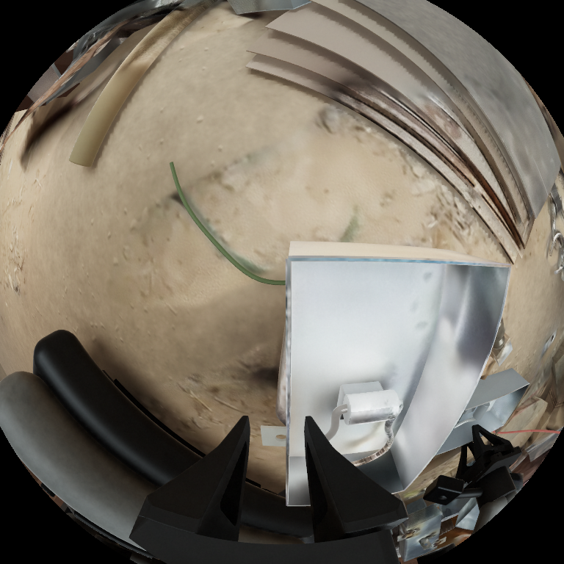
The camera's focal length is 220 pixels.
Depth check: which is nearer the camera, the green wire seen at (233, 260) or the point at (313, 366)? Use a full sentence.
Between the green wire seen at (233, 260) and the point at (313, 366), the one more in the foreground is the point at (313, 366).
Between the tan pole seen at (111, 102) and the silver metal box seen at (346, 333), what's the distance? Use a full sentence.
As the crow flies, the tan pole seen at (111, 102) to the silver metal box seen at (346, 333) is 31 cm.
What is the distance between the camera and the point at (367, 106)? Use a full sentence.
From the viewpoint of this photo, the point at (367, 106) is 14 cm away.
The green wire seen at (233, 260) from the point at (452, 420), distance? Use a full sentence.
Going straight from the green wire seen at (233, 260) to the point at (452, 420) covers 20 cm.
